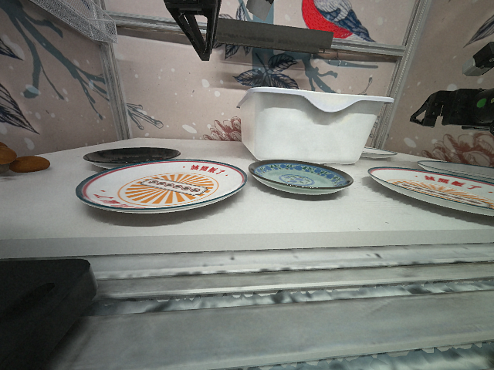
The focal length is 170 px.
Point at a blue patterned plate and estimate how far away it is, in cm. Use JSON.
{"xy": [302, 176], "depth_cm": 27.9}
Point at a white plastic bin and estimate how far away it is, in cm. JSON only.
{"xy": [334, 127], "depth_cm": 35.2}
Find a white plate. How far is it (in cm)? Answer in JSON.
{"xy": [162, 194], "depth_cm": 18.3}
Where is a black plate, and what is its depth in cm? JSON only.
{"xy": [153, 153], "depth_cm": 37.6}
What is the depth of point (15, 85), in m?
0.372
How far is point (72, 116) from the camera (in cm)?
50.3
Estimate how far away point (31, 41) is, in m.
0.400
